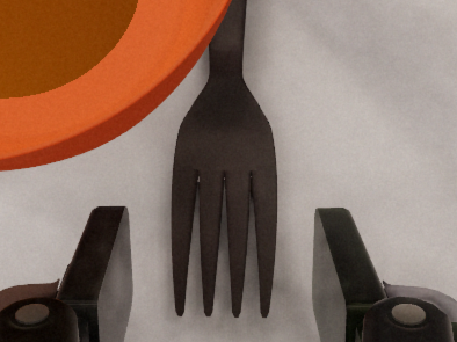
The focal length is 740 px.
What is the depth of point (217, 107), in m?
0.186
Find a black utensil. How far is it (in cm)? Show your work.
Pixel: (229, 137)
Edges: (177, 134), (272, 134)
Size in pixels = 272 - 177 = 95 px
True size ~ 2.3 cm
Distance from the camera = focal length * true size / size in pixels = 740 * 2.3 / 95 = 17.9 cm
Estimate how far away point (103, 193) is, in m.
0.182
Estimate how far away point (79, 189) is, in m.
0.183
